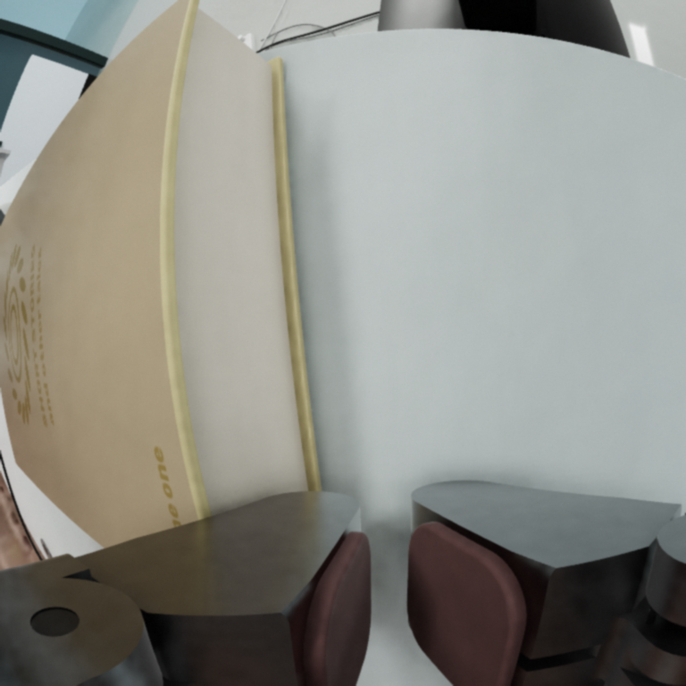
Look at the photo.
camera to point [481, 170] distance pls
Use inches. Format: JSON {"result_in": 2.7}
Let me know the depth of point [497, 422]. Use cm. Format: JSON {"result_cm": 7.1}
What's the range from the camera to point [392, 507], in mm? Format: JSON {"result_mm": 83}
